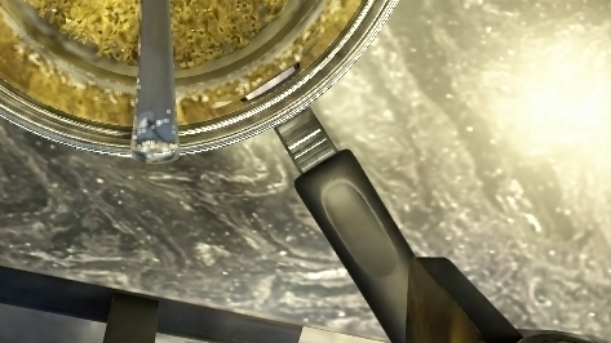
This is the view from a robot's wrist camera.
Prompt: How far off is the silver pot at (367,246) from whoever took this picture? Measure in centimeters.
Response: 24 centimetres

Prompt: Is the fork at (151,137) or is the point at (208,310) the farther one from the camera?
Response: the point at (208,310)

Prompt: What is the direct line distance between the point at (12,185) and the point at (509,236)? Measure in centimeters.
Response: 25 centimetres

